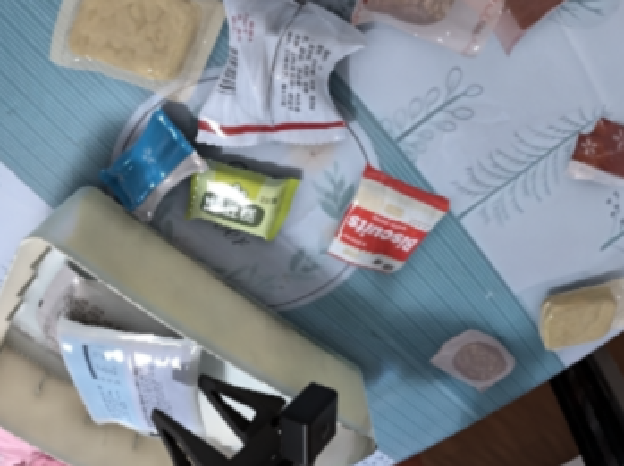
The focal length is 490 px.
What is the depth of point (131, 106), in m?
0.298
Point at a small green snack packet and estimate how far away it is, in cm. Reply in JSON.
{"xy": [226, 199], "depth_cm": 32.9}
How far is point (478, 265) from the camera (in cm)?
40.5
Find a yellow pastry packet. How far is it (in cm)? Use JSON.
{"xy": [131, 33], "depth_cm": 24.4}
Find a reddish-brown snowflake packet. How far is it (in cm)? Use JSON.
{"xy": [610, 159], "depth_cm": 34.4}
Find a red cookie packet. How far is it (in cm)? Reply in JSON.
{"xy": [365, 236], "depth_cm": 37.2}
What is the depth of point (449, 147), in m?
0.340
